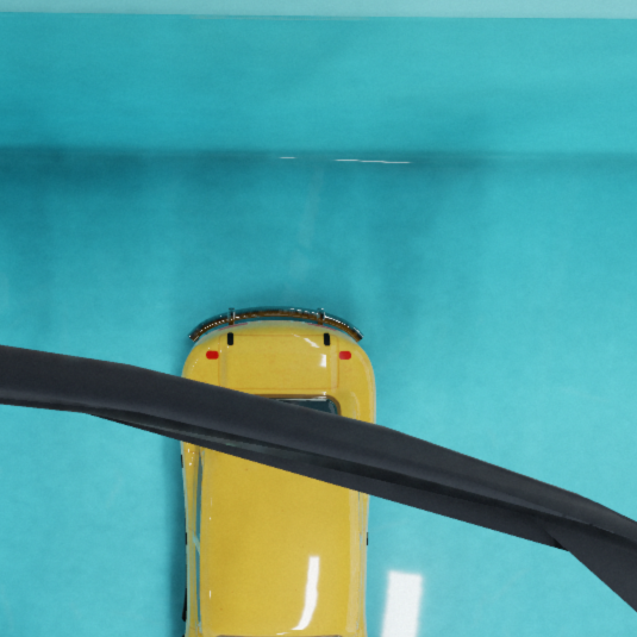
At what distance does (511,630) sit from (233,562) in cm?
9.0

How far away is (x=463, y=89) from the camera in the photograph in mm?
144

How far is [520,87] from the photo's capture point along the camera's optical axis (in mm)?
143

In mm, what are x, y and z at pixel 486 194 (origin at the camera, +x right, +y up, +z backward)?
(42, 32, -209)

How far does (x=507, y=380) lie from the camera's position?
0.21 metres

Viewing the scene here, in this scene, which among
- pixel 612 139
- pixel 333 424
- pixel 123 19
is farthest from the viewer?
pixel 612 139

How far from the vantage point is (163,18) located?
0.343 ft

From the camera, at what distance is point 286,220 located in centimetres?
20.4

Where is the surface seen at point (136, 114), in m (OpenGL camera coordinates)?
(-0.037, 0.041, -0.160)

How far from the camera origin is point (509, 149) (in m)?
0.20

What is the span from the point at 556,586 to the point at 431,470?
0.20m

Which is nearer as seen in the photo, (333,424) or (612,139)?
(333,424)

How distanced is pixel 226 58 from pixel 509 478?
3.82 inches

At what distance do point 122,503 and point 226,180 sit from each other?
88 mm

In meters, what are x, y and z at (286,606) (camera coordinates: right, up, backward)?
(-0.007, -0.062, -0.174)

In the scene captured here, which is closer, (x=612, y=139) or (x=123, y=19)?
(x=123, y=19)

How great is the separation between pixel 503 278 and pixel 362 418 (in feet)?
0.18

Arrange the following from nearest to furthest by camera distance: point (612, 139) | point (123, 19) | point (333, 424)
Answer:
point (333, 424)
point (123, 19)
point (612, 139)

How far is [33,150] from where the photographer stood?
0.20 meters

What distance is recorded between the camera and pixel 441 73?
0.436 ft

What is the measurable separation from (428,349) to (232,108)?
8.7 cm

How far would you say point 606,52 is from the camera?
0.12m
